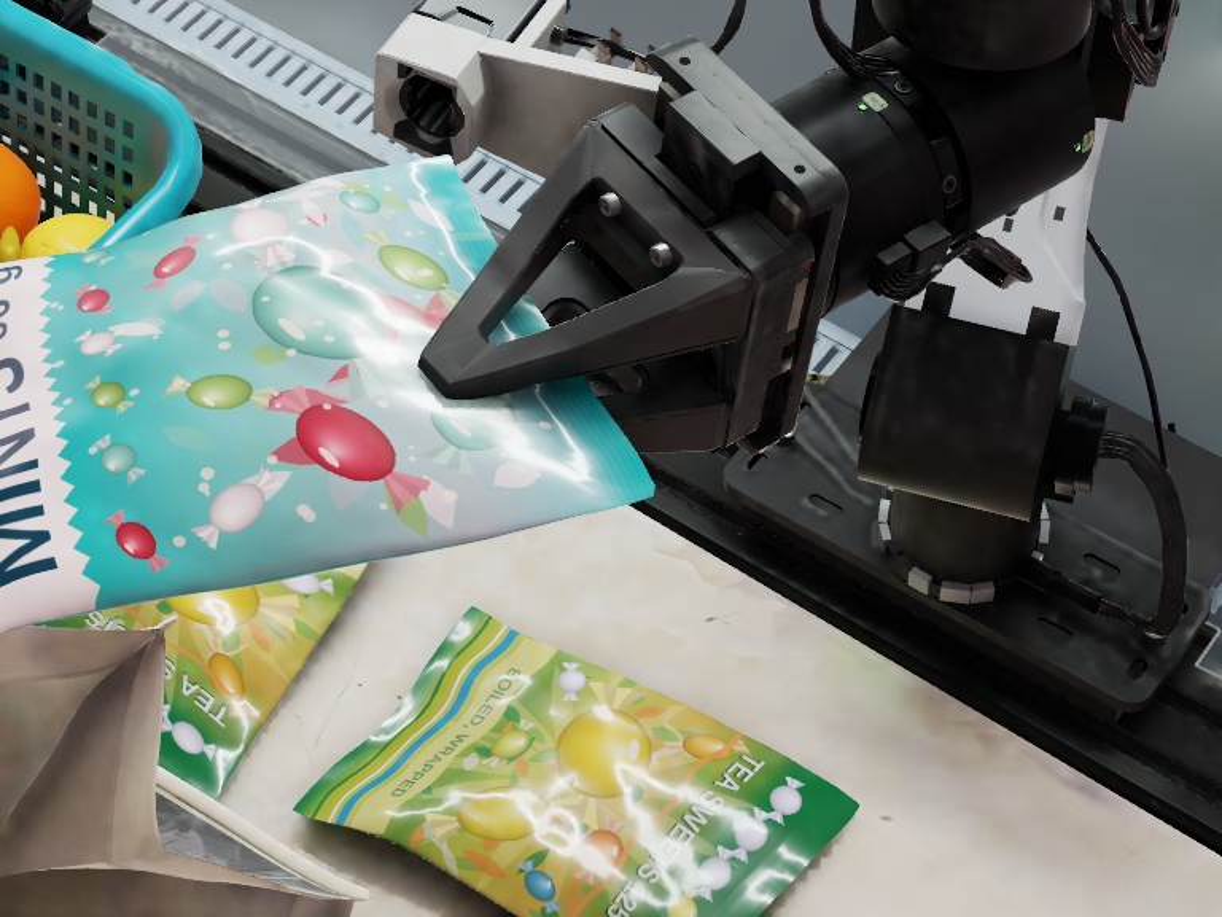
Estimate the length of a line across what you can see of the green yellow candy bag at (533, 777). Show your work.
Actual size ~ 17.3 cm
Edges: (393, 712), (779, 893)
Apparent size = sqrt((779 - 393)**2 + (893 - 712)**2) = 426 px
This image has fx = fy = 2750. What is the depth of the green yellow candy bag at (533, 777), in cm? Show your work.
Distance = focal length * actual size / apparent size = 2750 * 17.3 / 426 = 111.7 cm
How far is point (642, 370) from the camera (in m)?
0.714
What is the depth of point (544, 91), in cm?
73.8
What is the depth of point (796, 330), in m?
0.707
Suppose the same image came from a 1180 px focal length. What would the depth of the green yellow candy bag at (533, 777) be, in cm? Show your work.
Distance = focal length * actual size / apparent size = 1180 * 17.3 / 426 = 47.9 cm
